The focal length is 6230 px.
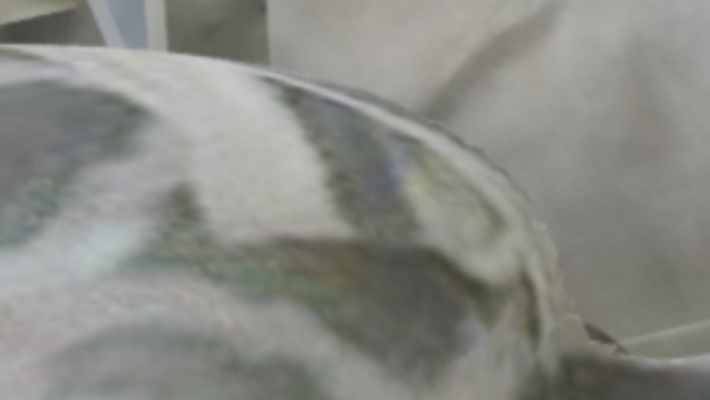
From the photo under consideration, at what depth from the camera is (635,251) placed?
2.060m

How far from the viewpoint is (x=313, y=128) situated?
5.149 ft

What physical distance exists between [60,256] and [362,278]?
0.076m

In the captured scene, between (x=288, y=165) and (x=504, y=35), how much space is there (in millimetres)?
600

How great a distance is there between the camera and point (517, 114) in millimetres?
2108

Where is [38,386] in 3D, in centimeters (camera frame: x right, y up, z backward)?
(-7.5, -4.4, -148.4)

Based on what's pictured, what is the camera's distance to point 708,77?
6.966ft

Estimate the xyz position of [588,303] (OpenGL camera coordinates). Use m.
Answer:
(0.076, -0.034, -2.045)

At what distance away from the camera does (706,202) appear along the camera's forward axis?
207.7 cm

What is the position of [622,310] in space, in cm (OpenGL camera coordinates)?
(8.8, -3.6, -204.3)

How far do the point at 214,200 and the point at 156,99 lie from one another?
0.149 ft

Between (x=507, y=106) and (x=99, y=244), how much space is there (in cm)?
60.9

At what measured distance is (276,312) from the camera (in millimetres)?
1510

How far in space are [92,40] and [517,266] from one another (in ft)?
2.020

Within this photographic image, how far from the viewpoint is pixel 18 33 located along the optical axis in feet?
7.112

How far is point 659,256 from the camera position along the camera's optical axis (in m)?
2.059

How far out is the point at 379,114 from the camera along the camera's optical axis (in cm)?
158.9
